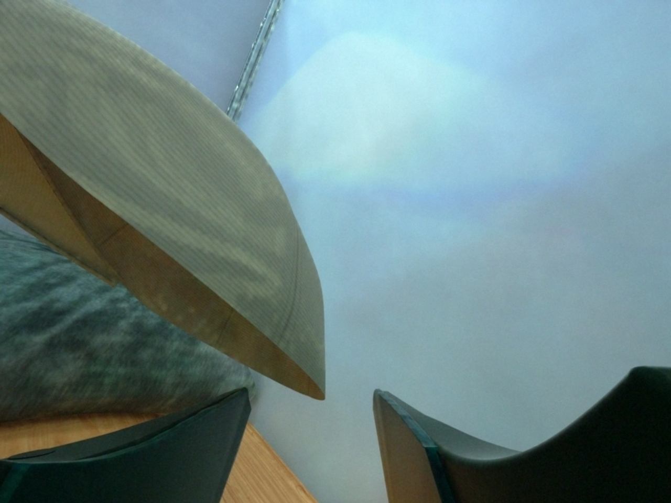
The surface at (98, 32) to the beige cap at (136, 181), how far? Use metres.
0.046 metres
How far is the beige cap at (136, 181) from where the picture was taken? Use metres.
0.056 metres
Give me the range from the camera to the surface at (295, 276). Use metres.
0.093 metres
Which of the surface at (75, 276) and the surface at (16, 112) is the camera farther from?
the surface at (75, 276)
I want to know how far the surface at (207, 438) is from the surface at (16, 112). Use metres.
0.090 metres
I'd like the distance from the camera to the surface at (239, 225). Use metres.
0.073 metres
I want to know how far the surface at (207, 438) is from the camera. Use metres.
0.081 metres
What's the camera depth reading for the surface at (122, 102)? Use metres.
0.061 metres
